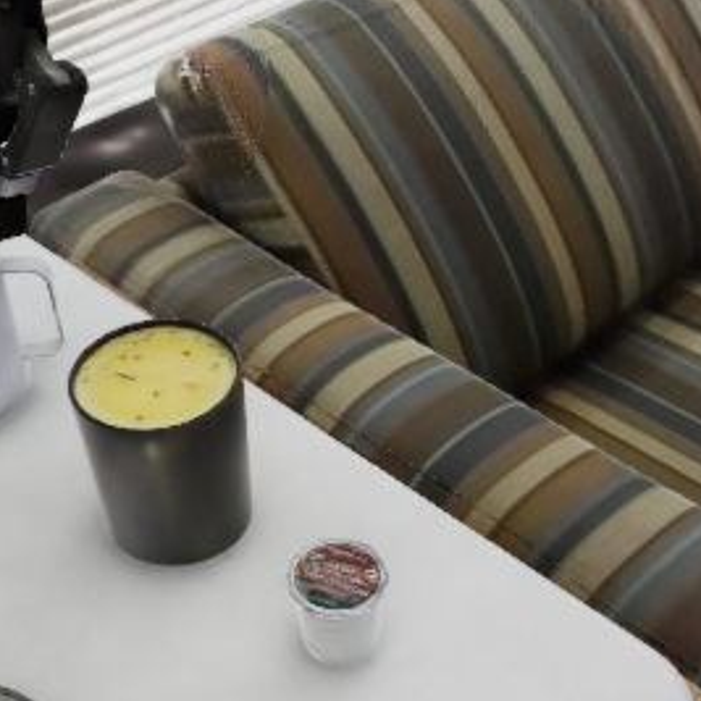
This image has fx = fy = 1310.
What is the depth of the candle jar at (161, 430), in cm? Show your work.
True size ≈ 13.0 cm
Opposite edges: (146, 320), (181, 564)
Size in the image = √((181 − 146)² + (564 − 320)²) = 246 px
Depth = focal length × true size ÷ size in the image = 1310 × 13.0 ÷ 246 = 69.2 cm
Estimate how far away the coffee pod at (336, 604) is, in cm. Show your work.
True size ≈ 6.2 cm
Opposite edges: (336, 535), (336, 664)
Size in the image = 664 − 535 = 129 px
Depth = focal length × true size ÷ size in the image = 1310 × 6.2 ÷ 129 = 63.0 cm
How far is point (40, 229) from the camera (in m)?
1.053
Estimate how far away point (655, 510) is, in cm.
76.4
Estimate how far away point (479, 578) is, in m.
0.670
